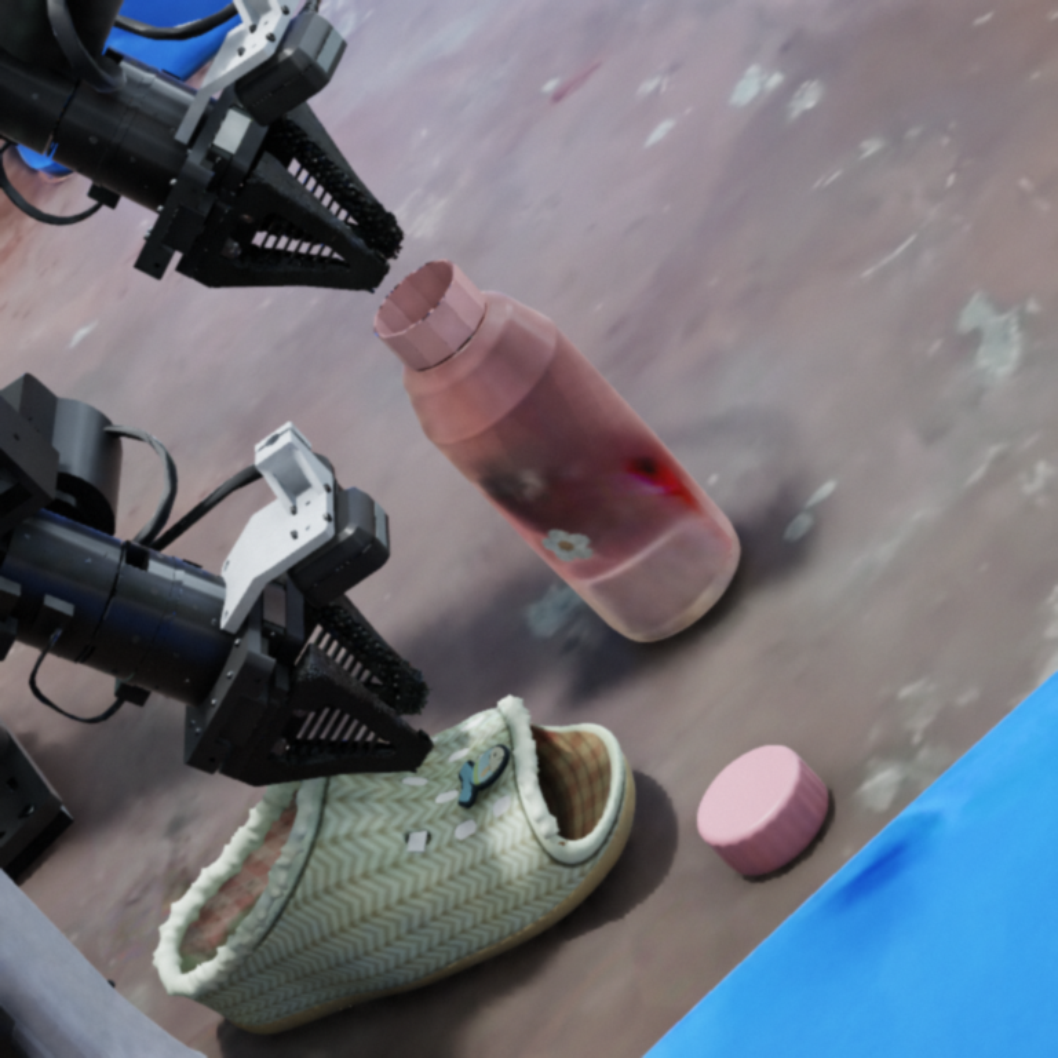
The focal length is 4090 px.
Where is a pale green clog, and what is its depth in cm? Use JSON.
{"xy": [258, 919], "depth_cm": 181.6}
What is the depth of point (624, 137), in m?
2.293
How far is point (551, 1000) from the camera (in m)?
1.770
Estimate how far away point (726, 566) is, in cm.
189.8
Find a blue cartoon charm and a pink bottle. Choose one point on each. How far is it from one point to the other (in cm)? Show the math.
Blue cartoon charm: at (491, 770), depth ≈ 178.2 cm
Pink bottle: at (517, 440), depth ≈ 183.3 cm
Difference across the image ≈ 14.6 cm
Depth difference = 183.3 - 178.2 = 5.1 cm
Distance = sqrt(difference across the image^2 + depth difference^2) = sqrt(14.6^2 + 5.1^2) = 15.5 cm
